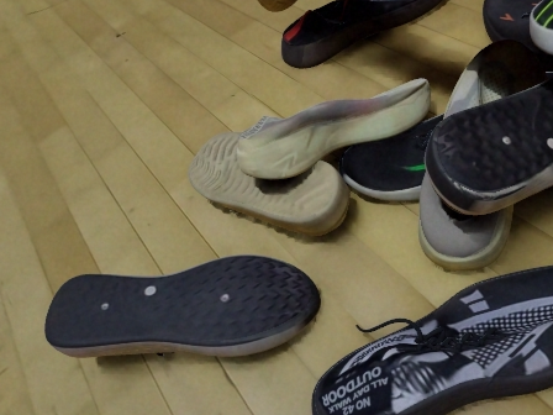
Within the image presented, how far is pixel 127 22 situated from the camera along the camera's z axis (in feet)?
3.548

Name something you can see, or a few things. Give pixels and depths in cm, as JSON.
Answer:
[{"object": "upturned black soled shoe", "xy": [262, 305], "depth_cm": 47.2}]

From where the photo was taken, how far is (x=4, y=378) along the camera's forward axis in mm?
570

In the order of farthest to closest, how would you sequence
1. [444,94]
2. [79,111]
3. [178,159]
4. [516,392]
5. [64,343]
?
[79,111]
[178,159]
[444,94]
[64,343]
[516,392]

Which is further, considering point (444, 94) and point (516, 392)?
point (444, 94)

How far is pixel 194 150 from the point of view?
28.63 inches

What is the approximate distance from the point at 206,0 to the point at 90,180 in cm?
48.0

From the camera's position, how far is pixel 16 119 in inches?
37.85

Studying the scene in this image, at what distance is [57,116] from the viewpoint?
918 millimetres

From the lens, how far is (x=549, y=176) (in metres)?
0.416

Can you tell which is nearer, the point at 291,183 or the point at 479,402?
the point at 479,402

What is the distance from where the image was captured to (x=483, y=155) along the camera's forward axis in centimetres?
40.8

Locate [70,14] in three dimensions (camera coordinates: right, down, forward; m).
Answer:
(-0.482, -0.453, 1.216)

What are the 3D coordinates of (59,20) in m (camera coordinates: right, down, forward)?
(-0.507, -0.438, 1.213)

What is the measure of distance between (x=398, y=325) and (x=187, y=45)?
679 millimetres

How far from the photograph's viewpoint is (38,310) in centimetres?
62.1

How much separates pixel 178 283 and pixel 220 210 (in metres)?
0.153

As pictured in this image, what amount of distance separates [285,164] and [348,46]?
12.69 inches
